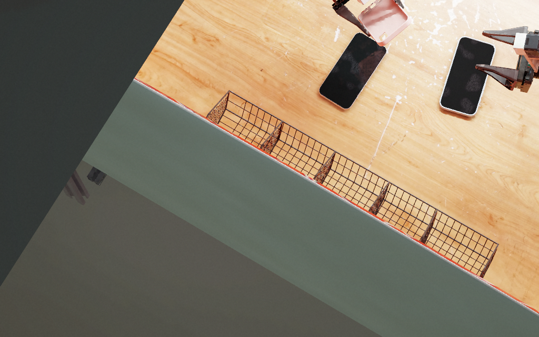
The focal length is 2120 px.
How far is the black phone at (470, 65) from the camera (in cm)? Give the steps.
Actual size ≈ 14.5 cm
Edge pixels: (456, 110), (478, 41)
Apparent size = √((478 − 456)² + (110 − 41)²) = 72 px
Depth = focal length × actual size / apparent size = 2120 × 14.5 / 72 = 426.9 cm
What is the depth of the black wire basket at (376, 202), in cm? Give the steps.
Actual size ≈ 56.6 cm
Edge pixels: (217, 102), (491, 261)
Apparent size = √((491 − 217)² + (261 − 102)²) = 317 px
Depth = focal length × actual size / apparent size = 2120 × 56.6 / 317 = 378.5 cm
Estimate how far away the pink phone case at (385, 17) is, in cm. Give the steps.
Actual size ≈ 7.7 cm
Edge pixels: (368, 32), (400, 6)
Apparent size = √((400 − 368)² + (32 − 6)²) = 41 px
Depth = focal length × actual size / apparent size = 2120 × 7.7 / 41 = 398.1 cm
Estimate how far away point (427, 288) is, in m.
3.356
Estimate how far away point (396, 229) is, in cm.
309.3
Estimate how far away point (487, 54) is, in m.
4.093
